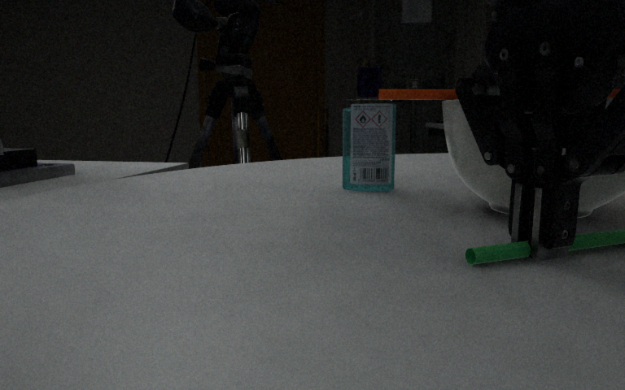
Input: So is the green straw at pixel 500,249 further from the camera than 11 centimeters, would you say? Answer yes or no.
Output: yes
Input: The green straw at pixel 500,249 is how far from the orange straw at pixel 401,94?
Output: 17.8 centimeters
Input: So which is further, the orange straw at pixel 401,94 or the teal sanitizer bottle at pixel 360,158?
Output: the teal sanitizer bottle
Input: The spot at 484,110 and the spot at 319,291: which is further from the camera?
Output: the spot at 484,110
